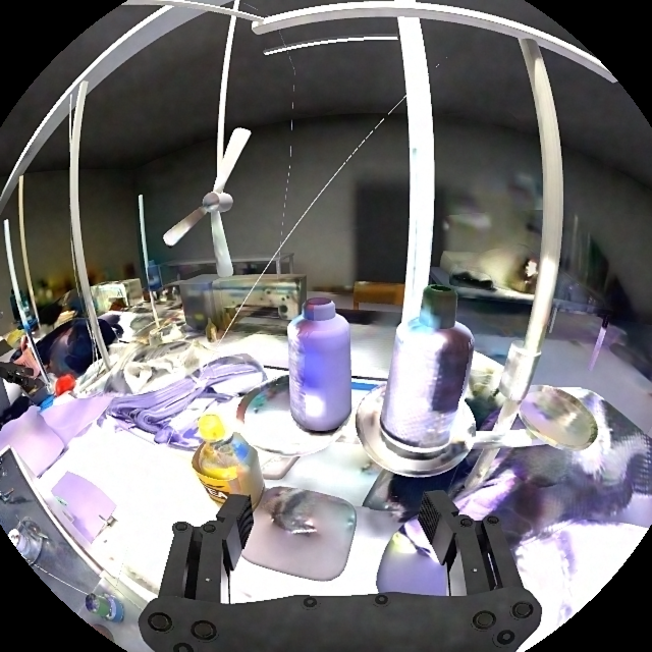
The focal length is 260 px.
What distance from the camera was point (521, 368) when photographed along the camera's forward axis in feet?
0.62

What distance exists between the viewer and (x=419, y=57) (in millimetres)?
234

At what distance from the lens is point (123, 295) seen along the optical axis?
4.248 feet

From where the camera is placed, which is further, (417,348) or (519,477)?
(519,477)

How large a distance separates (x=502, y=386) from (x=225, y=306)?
3.420ft

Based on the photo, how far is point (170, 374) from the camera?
2.126ft

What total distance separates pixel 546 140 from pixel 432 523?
0.874 feet

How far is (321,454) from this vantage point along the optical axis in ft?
1.80

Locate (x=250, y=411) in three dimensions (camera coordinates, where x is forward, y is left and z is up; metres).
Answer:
(0.266, 0.082, -0.092)

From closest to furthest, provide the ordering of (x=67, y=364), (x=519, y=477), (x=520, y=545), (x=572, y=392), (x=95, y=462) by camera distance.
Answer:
(x=520, y=545), (x=519, y=477), (x=572, y=392), (x=95, y=462), (x=67, y=364)

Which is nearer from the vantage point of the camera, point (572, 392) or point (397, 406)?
point (397, 406)

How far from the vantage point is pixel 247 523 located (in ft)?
0.26

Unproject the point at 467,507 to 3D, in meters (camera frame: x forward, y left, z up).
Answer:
(0.236, -0.173, -0.223)

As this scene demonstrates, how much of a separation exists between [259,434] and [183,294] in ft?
3.31

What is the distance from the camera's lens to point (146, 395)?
0.59m

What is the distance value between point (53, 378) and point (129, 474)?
76.3 centimetres

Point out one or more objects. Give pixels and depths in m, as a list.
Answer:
- lilac thread cone (309, 377): 0.213 m
- thread stand (566, 429): 0.195 m

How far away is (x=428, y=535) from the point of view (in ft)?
0.25
